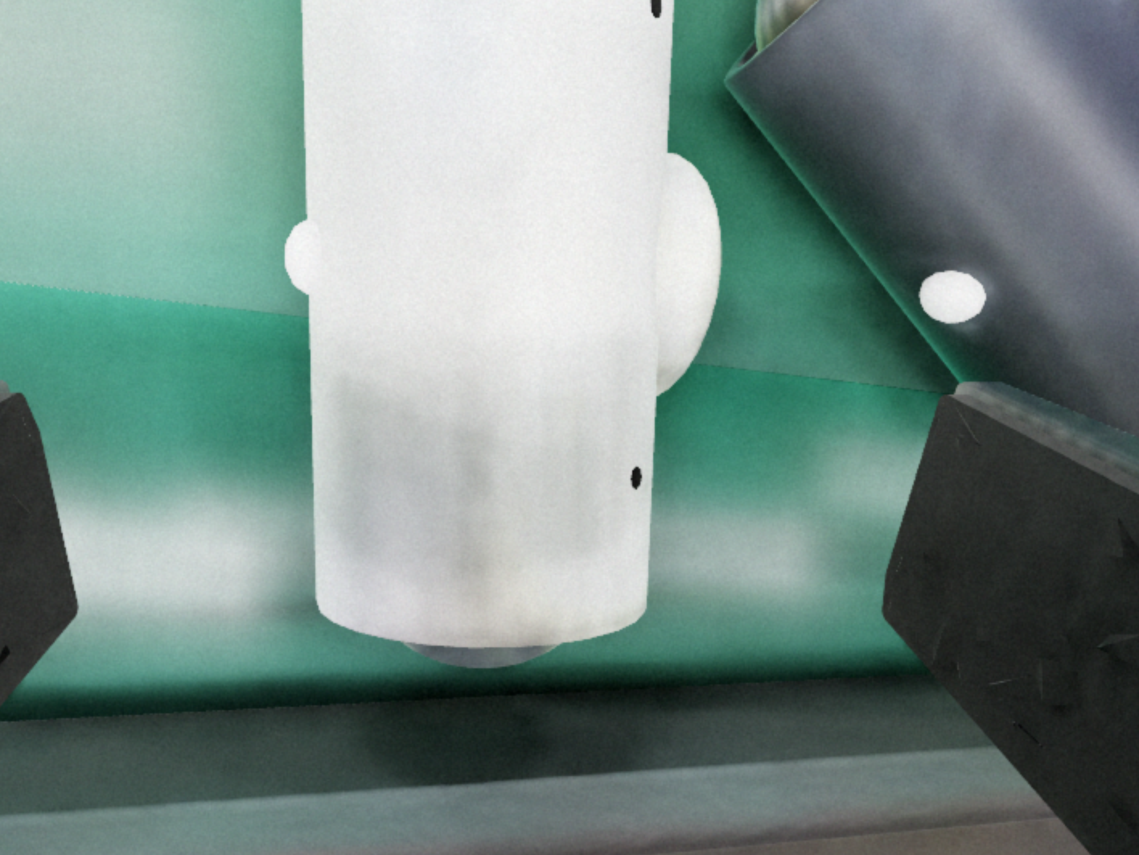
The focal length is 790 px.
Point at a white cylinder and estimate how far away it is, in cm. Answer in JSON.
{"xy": [528, 158], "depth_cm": 9.3}
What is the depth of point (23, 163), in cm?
13.0
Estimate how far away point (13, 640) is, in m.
0.07
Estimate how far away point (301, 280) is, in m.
0.11
